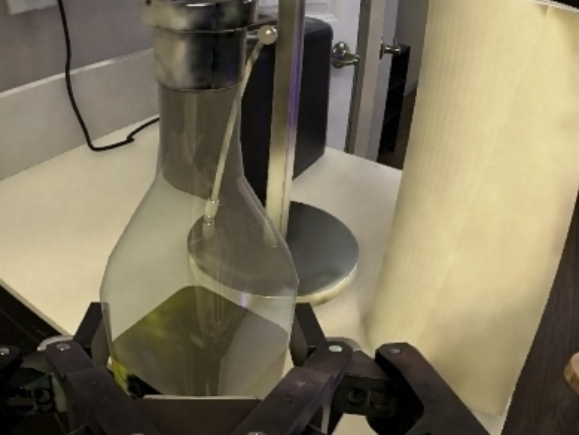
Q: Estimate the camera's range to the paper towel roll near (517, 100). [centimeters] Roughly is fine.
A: 25cm
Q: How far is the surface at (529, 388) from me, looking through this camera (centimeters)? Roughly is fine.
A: 153cm
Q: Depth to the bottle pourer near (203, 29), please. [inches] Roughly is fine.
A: 4in
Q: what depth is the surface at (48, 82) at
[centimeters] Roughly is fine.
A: 59cm
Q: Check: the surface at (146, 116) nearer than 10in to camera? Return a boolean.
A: False
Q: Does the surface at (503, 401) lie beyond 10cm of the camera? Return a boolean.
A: True
